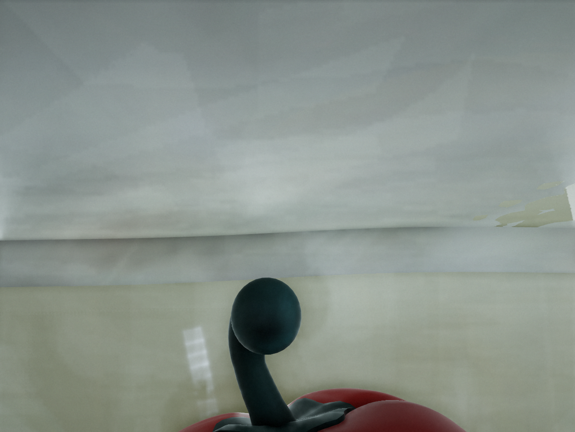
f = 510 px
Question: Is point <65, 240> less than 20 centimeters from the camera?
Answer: yes

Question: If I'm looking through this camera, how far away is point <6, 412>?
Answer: 11.2 centimeters

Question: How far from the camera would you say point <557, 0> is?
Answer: 2.9 centimeters

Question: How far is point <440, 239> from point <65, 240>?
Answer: 8.4 centimeters

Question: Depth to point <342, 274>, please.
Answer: 11.7 centimeters

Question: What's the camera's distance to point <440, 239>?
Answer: 11.4 centimeters

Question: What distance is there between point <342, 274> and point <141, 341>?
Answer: 4.8 centimeters

